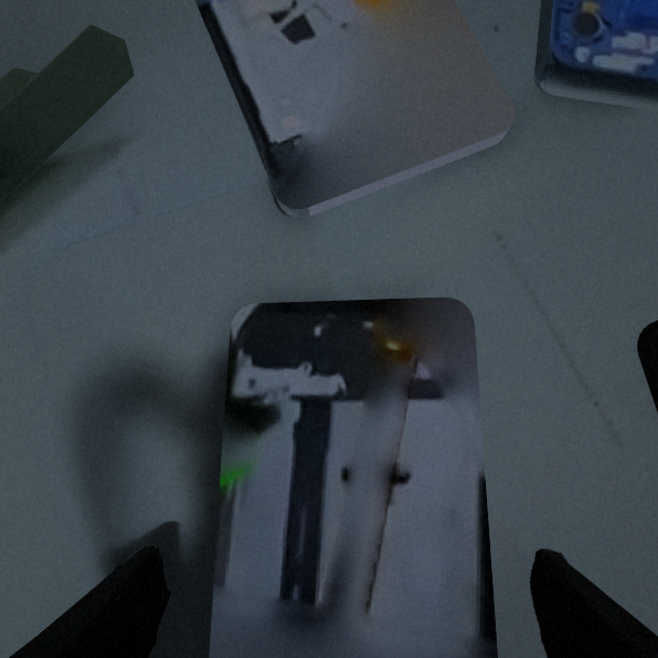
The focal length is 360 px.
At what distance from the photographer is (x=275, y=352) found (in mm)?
105

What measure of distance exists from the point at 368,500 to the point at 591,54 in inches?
5.93

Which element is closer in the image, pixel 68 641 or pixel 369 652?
pixel 68 641

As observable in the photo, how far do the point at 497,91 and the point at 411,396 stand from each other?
101 millimetres

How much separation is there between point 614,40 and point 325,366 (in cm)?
13.6

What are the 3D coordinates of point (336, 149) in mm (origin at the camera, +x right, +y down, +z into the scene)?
(2, -57, 116)

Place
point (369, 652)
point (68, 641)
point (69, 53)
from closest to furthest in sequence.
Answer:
point (68, 641)
point (369, 652)
point (69, 53)

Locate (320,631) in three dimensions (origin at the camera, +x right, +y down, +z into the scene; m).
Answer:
(-0.002, 0.078, 0.093)

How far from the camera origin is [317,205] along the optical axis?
11.4 centimetres

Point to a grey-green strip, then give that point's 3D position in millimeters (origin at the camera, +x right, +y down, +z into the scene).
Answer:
(20, 126), at (-94, -62, 113)

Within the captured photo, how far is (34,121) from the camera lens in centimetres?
11.4

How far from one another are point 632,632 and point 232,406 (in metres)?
0.095

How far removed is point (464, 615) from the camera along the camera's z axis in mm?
92

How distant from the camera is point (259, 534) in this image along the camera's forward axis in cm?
9.8

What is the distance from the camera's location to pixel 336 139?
0.117m

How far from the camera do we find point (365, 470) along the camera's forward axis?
0.099 m

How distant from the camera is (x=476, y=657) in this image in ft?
0.298

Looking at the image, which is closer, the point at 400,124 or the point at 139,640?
the point at 139,640
